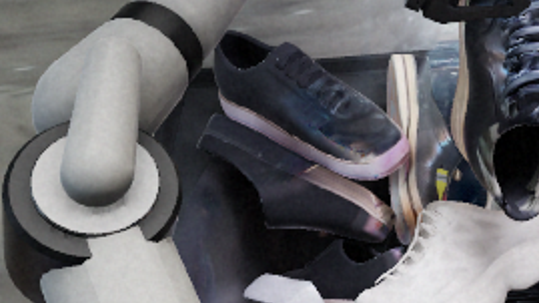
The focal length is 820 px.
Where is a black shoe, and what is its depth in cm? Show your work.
Pixel: (351, 205)
Edges: (196, 144), (380, 241)
Size in pixels = sqrt((380 - 196)**2 + (241 - 144)**2) = 208 px
Physical size ~ 24.0 cm
Depth = focal length * physical size / size in pixels = 820 * 24.0 / 208 = 94.6 cm
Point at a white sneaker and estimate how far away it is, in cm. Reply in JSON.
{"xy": [467, 275], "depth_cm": 81.1}
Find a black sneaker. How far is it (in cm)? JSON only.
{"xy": [527, 73], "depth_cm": 69.7}
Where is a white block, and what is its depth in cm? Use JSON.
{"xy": [307, 301], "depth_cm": 91.2}
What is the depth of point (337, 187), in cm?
94.0
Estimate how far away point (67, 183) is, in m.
0.395
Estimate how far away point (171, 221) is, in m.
0.417
